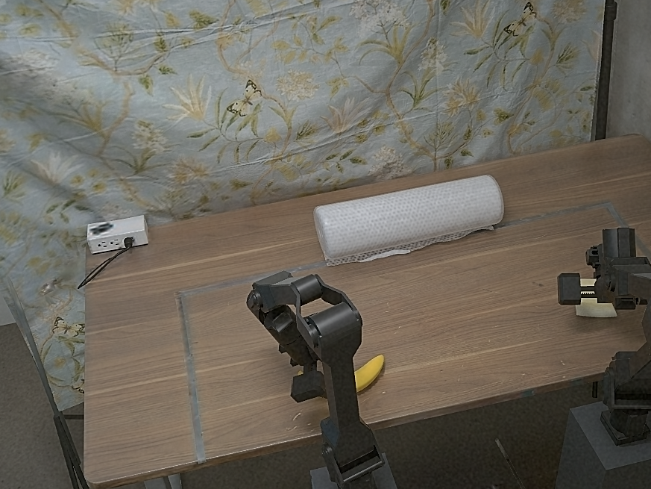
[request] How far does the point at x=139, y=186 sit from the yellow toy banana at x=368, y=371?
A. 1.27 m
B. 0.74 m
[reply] B
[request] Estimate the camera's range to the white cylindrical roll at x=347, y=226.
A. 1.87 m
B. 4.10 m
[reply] A
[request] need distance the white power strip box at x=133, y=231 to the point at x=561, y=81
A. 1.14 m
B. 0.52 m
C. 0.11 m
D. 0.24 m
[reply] A
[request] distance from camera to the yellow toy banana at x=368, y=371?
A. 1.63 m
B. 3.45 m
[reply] A
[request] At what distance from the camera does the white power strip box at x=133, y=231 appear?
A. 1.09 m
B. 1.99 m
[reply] B
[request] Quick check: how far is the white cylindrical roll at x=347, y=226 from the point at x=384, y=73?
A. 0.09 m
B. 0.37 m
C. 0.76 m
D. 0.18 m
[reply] B
